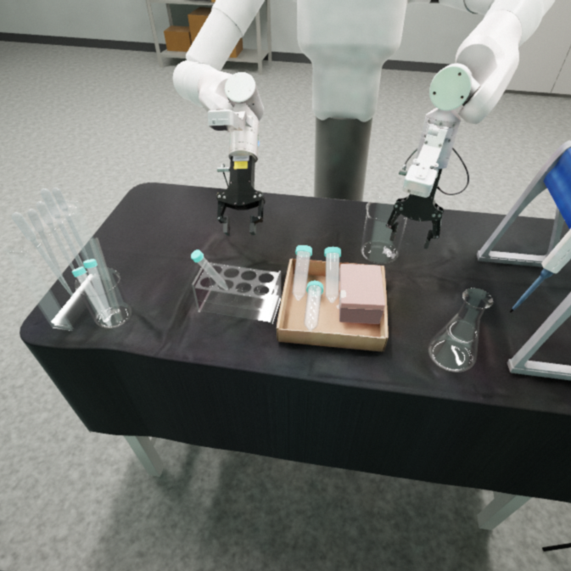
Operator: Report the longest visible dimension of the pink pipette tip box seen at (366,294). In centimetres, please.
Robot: 12.5
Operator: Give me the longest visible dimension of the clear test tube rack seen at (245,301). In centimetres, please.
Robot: 17.1
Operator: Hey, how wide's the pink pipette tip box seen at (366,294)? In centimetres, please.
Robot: 8.4
